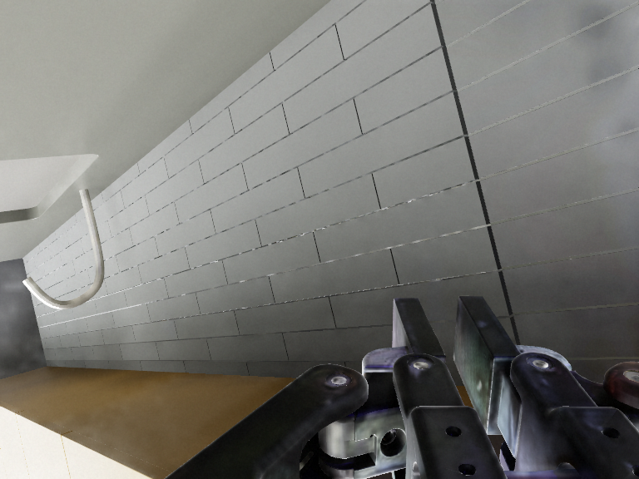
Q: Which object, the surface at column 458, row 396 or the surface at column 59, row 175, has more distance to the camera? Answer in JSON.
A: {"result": "surface at column 59, row 175"}
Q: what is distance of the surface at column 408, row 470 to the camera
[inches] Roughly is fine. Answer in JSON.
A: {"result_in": 4}
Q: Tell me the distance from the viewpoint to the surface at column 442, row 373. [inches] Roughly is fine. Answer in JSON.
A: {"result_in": 5}
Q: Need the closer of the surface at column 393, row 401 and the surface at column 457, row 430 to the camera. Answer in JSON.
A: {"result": "surface at column 457, row 430"}
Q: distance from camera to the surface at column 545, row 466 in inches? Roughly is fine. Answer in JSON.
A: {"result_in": 4}
